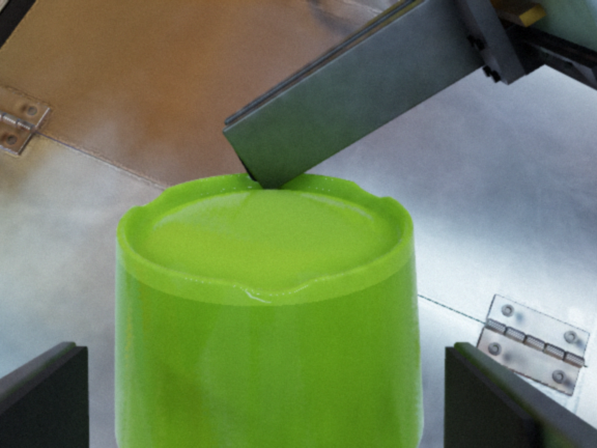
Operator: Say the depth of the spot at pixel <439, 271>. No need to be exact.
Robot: 15 inches
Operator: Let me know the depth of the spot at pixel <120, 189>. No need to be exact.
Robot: 16 inches
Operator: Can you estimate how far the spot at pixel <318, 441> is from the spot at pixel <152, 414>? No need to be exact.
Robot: 2 inches
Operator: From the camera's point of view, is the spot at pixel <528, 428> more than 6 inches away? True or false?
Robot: false
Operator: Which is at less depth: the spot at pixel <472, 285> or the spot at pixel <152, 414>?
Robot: the spot at pixel <152, 414>
